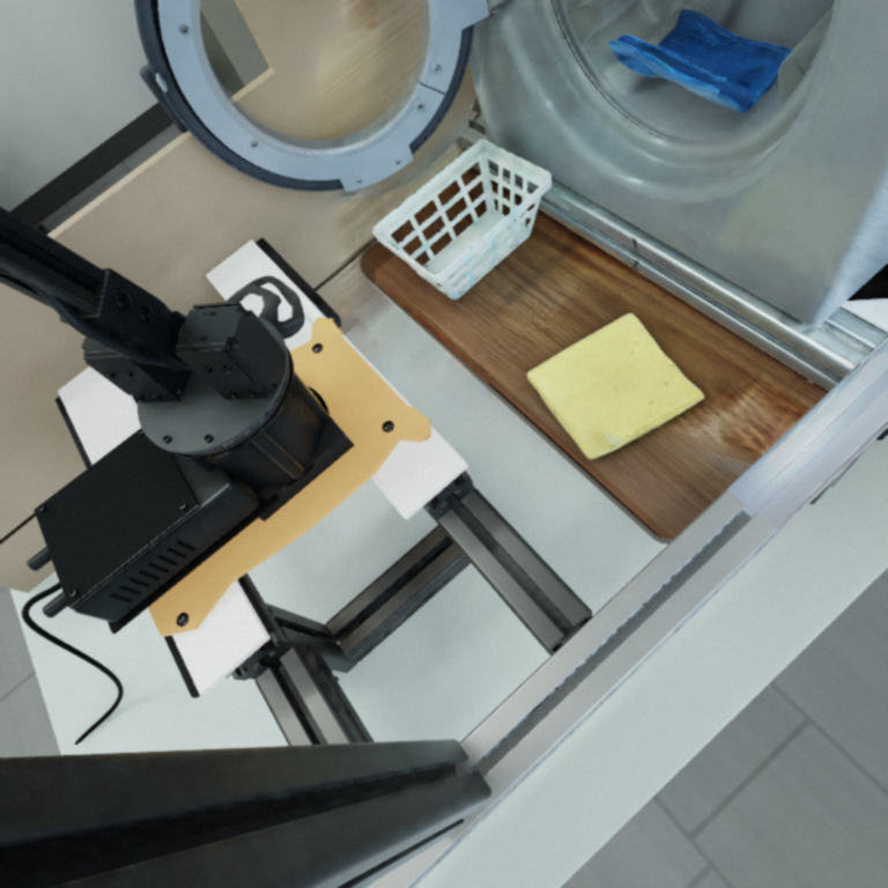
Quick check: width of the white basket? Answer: 0.102 m
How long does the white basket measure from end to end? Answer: 0.152 m
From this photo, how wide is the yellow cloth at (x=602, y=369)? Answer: 0.103 m
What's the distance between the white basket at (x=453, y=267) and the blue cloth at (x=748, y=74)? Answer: 0.261 m
